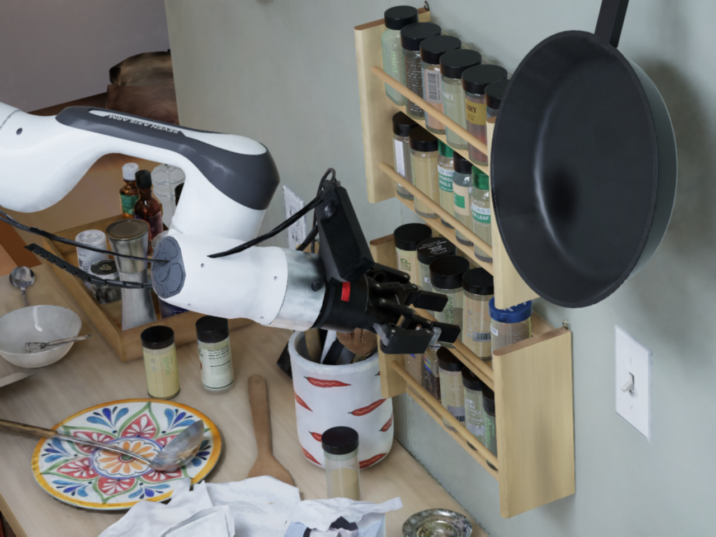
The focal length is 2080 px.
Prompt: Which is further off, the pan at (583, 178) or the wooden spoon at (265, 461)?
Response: The more distant is the wooden spoon.

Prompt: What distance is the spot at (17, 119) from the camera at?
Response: I'd say 2.35 metres.

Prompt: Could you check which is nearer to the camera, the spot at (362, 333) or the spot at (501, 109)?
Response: The spot at (501, 109), by the look of it.

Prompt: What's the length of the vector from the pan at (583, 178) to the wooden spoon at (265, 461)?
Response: approx 0.99 metres

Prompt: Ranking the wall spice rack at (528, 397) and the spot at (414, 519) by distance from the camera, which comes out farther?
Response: My answer is the spot at (414, 519).

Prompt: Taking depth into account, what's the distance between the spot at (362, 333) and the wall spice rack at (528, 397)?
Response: About 0.42 metres apart.

